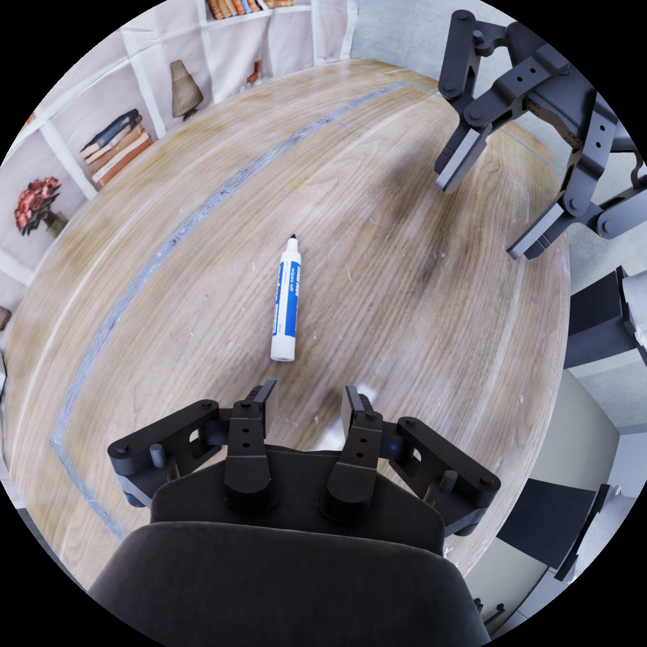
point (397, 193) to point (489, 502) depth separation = 206 mm
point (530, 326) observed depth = 216 mm
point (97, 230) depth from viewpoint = 232 mm
